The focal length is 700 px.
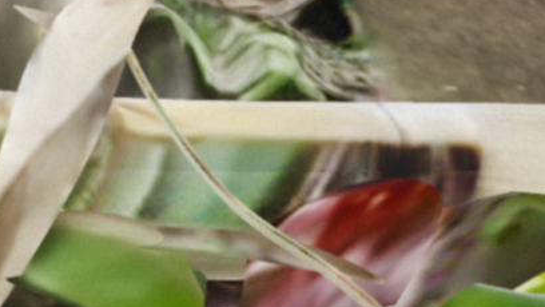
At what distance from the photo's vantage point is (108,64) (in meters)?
0.223

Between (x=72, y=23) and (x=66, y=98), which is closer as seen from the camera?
(x=66, y=98)

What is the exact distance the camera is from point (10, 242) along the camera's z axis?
0.613 feet

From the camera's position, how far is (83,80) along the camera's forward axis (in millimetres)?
218

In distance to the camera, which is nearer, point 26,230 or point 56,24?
point 26,230

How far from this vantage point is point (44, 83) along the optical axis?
0.213 m

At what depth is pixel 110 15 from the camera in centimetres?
24.3

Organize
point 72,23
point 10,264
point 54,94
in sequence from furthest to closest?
1. point 72,23
2. point 54,94
3. point 10,264

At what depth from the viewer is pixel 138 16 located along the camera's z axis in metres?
0.242

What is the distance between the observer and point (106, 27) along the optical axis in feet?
0.775

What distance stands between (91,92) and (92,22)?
0.035m

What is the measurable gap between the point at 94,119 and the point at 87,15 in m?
0.049

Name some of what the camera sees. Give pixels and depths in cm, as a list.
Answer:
- dry leaf (92, 52): 22.6 cm

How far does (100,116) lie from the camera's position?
20.9 centimetres

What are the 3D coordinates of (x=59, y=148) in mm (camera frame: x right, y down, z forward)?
(-61, -1, 200)

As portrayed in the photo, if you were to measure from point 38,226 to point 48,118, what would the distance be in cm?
3.5

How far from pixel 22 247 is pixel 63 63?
0.064 m

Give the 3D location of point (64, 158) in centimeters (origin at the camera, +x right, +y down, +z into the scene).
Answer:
(-5.9, 0.1, 19.9)
